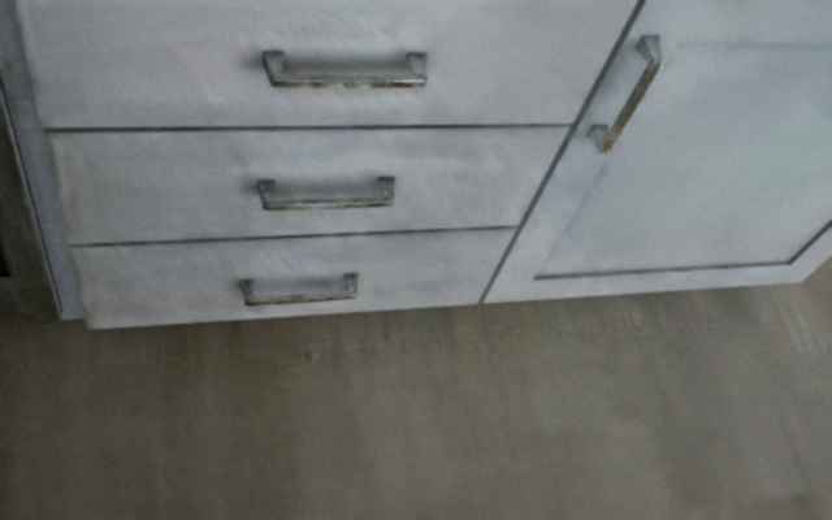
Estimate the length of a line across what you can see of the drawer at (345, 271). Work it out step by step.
Physical span ≈ 52.8 cm
Endpoints: (78, 287), (499, 262)
Apparent span = √((499 - 78)² + (287 - 262)²) = 422 px
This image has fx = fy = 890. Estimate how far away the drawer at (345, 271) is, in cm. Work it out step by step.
Distance = focal length · physical span / apparent span = 890 · 52.8 / 422 = 111.4 cm
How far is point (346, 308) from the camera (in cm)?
121.8
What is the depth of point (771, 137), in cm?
106.3
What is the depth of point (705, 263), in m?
1.323
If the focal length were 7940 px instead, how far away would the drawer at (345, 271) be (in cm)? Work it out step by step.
Distance = focal length · physical span / apparent span = 7940 · 52.8 / 422 = 993.4 cm
